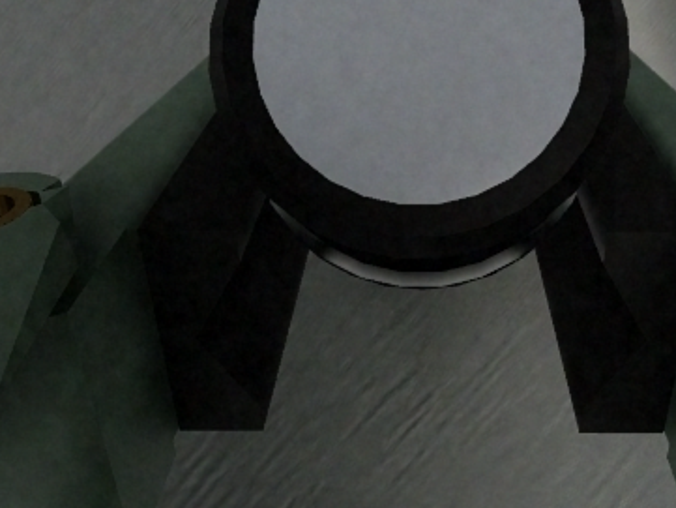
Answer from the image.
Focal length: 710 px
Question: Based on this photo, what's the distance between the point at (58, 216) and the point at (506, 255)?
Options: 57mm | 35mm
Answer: 35mm

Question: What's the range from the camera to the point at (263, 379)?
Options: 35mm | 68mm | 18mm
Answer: 68mm

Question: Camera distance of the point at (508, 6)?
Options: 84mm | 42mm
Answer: 42mm

